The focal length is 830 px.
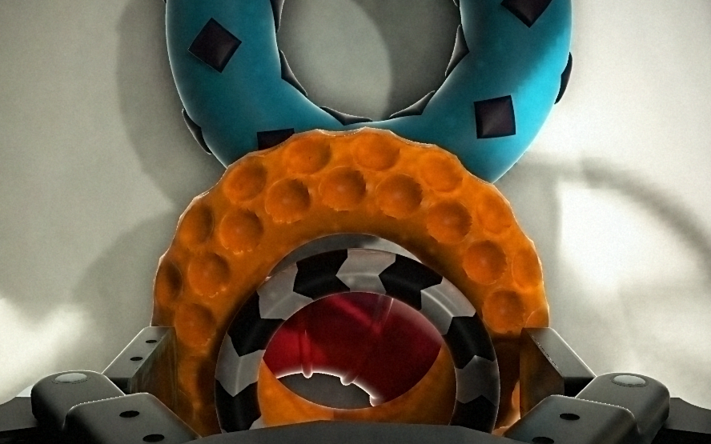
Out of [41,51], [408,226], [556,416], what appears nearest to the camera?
[556,416]

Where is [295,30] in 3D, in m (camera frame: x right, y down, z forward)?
(-0.016, -0.050, 0.214)

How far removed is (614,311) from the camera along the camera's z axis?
22.7 cm

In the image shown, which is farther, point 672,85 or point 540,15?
point 672,85

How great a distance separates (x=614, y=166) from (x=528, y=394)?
3.32 inches

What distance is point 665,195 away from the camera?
0.730ft

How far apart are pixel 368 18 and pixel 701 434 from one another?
13.3 cm

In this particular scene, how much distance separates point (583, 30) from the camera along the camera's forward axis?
21.6 cm

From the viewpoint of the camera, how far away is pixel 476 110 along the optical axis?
189 millimetres

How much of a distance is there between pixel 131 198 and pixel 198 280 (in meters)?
0.056

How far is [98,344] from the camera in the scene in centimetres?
22.5

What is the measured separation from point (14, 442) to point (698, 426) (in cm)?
10.1

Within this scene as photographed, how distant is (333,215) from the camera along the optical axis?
17.2 cm

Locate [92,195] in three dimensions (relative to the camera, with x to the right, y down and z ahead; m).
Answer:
(-0.070, -0.007, 0.219)

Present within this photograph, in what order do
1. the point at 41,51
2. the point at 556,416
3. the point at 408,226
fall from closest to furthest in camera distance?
the point at 556,416
the point at 408,226
the point at 41,51

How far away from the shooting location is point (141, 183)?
0.719 feet

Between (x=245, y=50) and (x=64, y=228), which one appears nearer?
(x=245, y=50)

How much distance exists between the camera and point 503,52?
18.9 cm

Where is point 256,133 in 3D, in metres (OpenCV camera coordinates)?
(-0.023, -0.020, 0.190)

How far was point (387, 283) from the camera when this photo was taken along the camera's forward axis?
168 millimetres

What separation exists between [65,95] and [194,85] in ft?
0.151

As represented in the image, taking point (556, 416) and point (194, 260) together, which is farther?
point (194, 260)

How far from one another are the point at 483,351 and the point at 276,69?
0.080m
